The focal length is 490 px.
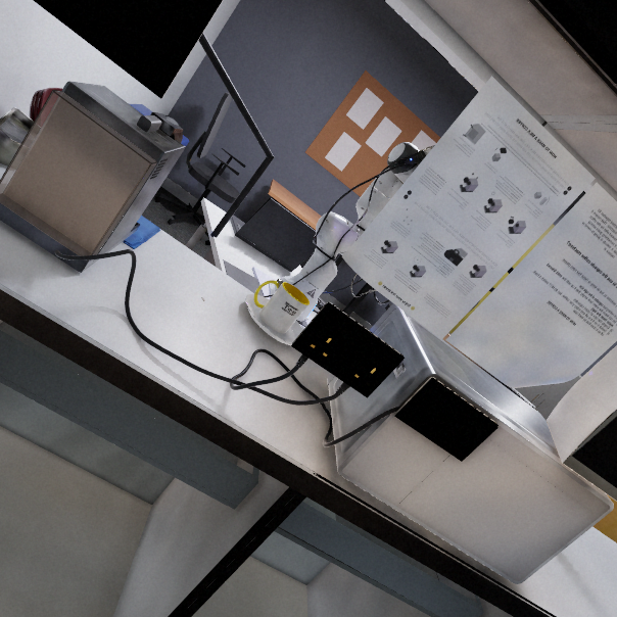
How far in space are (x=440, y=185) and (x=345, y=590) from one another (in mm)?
1328

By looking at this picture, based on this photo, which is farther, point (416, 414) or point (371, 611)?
point (371, 611)

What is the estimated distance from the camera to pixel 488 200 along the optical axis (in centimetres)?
63.4

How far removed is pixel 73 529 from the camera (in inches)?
50.50

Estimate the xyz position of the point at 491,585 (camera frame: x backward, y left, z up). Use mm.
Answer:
(-898, -337, -509)

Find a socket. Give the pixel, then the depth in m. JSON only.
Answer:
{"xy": [345, 336], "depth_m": 0.693}

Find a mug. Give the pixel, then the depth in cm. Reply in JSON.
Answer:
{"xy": [279, 303], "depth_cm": 113.1}

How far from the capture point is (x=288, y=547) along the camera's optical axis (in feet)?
5.241

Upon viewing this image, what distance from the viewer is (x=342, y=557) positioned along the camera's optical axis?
97.9 centimetres

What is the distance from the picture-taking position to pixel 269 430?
0.808 meters

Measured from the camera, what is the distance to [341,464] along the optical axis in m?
0.801

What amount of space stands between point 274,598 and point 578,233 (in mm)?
1416

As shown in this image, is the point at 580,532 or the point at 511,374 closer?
the point at 511,374

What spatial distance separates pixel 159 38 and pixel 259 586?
1.530m

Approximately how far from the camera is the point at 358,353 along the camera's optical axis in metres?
0.704

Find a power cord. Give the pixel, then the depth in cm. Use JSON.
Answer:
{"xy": [215, 376], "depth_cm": 78.4}

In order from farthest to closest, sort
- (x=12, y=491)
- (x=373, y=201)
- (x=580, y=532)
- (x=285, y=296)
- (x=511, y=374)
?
1. (x=373, y=201)
2. (x=12, y=491)
3. (x=285, y=296)
4. (x=580, y=532)
5. (x=511, y=374)

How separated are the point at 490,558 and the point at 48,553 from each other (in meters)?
1.023

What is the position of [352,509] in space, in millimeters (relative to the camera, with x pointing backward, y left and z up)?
(-817, -74, -335)

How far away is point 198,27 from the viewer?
0.548m
